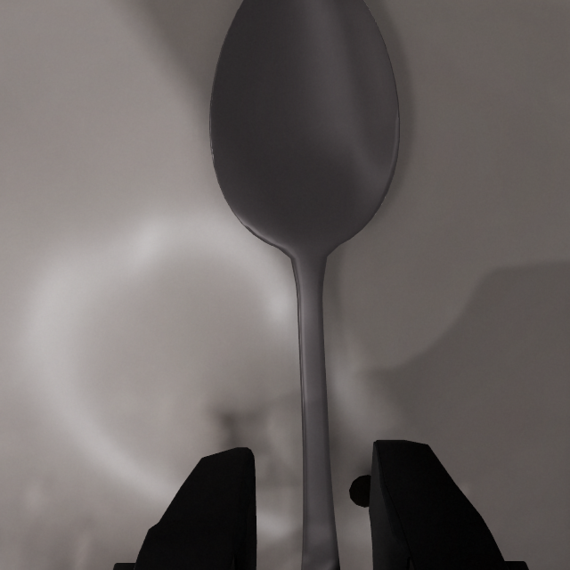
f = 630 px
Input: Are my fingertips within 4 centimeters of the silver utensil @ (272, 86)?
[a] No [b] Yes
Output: a
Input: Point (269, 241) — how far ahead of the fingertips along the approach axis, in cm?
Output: 1.2 centimeters.
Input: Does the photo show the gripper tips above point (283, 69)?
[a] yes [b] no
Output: b
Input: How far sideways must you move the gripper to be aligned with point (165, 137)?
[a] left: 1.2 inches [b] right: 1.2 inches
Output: a
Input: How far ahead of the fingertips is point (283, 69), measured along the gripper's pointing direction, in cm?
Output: 2.3 centimeters.
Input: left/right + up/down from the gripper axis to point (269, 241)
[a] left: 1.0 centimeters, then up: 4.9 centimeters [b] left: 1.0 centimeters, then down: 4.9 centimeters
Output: a
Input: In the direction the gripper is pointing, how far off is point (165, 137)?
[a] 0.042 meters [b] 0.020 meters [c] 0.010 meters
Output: b
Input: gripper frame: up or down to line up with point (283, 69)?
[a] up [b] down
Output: a
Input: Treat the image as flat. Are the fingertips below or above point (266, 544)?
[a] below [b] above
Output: b
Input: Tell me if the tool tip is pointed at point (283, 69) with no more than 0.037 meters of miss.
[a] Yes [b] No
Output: b
